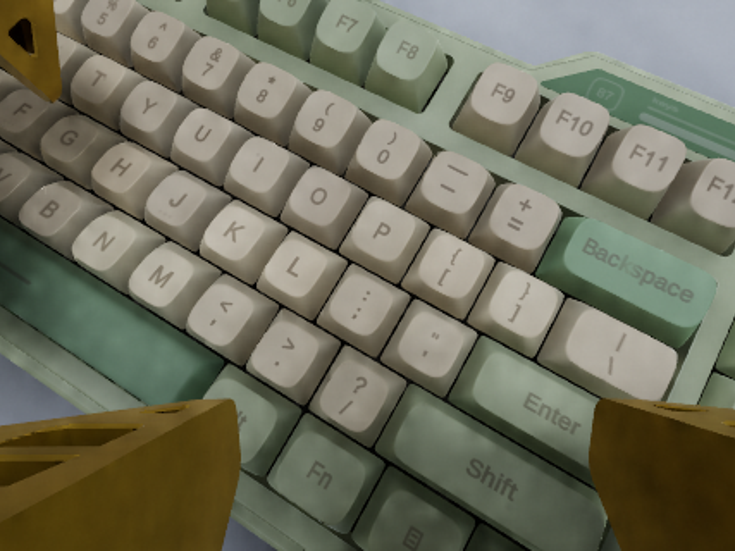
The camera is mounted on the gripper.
- Checking: how far is the surface at 599,317 from my camera right now, in millimetres?
- about 101 mm
- Distance of the surface at 162,152 from the lens, in millimetres?
- about 127 mm
- Please tell me the depth of the surface at 560,350 as seen from the camera. Give it in millimetres.
- about 101 mm
